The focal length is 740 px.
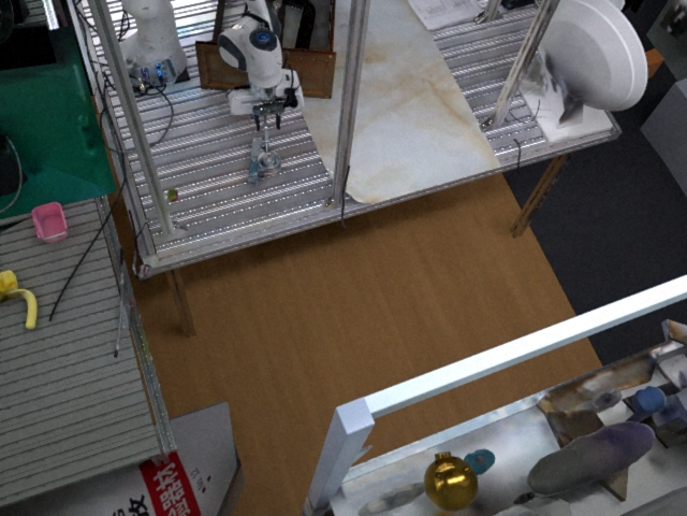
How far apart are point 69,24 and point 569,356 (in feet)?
7.681

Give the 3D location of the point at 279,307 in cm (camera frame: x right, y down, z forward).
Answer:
(-23.6, 18.5, 274.3)

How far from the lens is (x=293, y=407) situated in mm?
2585

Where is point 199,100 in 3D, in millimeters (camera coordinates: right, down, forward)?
(-432, -470, 2215)

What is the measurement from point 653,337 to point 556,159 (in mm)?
848

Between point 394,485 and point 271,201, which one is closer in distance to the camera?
point 394,485

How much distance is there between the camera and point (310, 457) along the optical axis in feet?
8.258

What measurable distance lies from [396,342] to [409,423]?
298 mm

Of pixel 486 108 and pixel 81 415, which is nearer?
pixel 81 415

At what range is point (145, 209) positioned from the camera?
2052mm

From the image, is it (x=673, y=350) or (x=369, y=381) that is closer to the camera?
(x=673, y=350)

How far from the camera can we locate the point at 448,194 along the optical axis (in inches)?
118.96

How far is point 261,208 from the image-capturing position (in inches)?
81.69

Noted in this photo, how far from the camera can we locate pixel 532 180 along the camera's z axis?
308.1 cm

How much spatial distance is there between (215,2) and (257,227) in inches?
32.64

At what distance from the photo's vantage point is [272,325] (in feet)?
8.894

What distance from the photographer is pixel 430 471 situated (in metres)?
1.796
